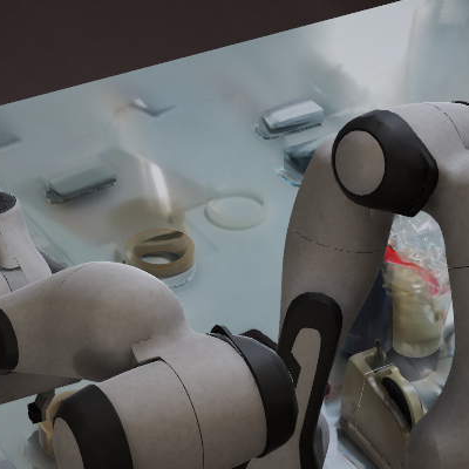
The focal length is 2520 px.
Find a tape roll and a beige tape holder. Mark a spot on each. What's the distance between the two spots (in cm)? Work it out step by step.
Tape roll: at (171, 240), depth: about 348.7 cm
Beige tape holder: at (368, 419), depth: about 311.8 cm
Gap across the image: about 32.2 cm
Depth gap = 348.7 - 311.8 = 36.9 cm
Total distance = sqrt(gap across the image^2 + depth gap^2) = sqrt(32.2^2 + 36.9^2) = 49.0 cm
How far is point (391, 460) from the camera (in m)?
3.088
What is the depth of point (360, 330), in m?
3.265
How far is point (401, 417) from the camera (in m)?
3.068
